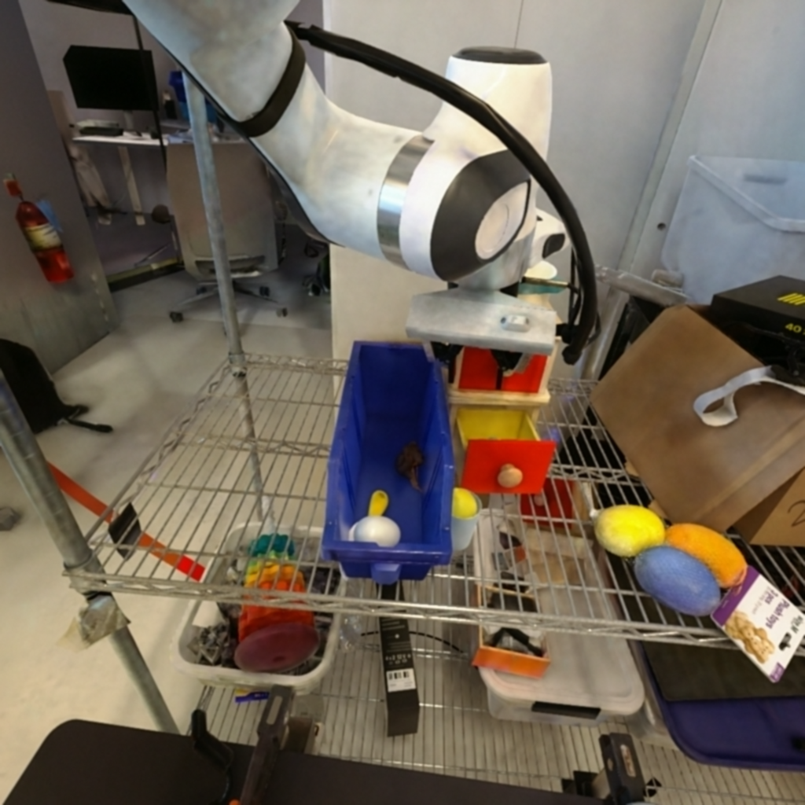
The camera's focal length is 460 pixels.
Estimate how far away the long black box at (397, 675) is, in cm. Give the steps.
True span ≈ 6.4 cm
Endpoints: (382, 676), (414, 674)
Span in pixels = sqrt((414 - 382)^2 + (676 - 674)^2) = 32 px
Depth = focal length * true span / span in pixels = 460 * 6.4 / 32 = 92.0 cm
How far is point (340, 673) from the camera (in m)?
1.12
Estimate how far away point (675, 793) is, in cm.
96.0
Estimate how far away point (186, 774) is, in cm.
34.3
